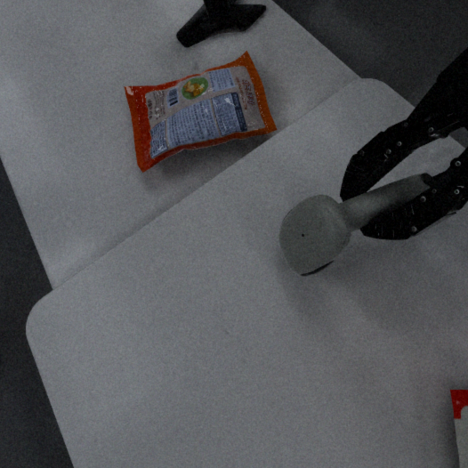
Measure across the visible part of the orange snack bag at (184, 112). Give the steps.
Real size ≈ 22.3 cm
Edge pixels: (133, 129), (264, 88)
Size in pixels = sqrt((264 - 133)^2 + (129 - 88)^2) = 137 px
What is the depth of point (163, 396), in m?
0.33
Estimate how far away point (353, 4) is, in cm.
149.2
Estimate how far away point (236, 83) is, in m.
0.44
